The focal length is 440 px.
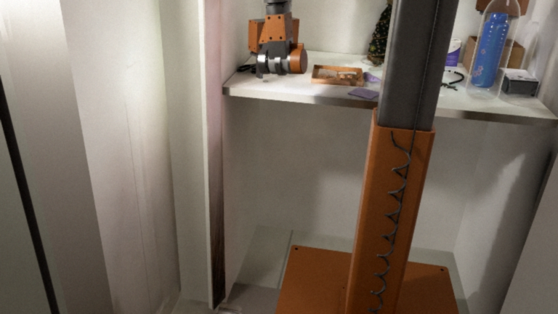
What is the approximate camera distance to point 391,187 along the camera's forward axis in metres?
1.085

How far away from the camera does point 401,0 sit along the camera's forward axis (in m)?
0.907

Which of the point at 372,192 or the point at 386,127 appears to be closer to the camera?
the point at 386,127

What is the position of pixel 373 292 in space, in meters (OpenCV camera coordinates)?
(0.250, 0.358, 1.171)

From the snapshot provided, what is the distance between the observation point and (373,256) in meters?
1.185

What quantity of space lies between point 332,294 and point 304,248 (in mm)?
241

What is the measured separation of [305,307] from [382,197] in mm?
489

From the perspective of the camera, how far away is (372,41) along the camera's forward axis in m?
1.651

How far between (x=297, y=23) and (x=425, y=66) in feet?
1.689

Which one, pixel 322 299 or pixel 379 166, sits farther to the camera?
pixel 322 299

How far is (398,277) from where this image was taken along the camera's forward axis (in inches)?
47.26

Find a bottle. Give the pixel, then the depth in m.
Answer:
(488, 75), 1.253 m

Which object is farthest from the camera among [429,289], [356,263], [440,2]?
[429,289]

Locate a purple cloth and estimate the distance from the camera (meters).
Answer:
(365, 91), 1.320 meters

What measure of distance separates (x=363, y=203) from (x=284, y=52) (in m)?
0.424

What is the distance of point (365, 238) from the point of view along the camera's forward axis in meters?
1.164

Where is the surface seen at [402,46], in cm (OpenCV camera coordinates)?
(26.4, -23.4, 94.6)

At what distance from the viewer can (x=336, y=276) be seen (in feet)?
4.941

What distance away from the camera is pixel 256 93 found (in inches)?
51.73
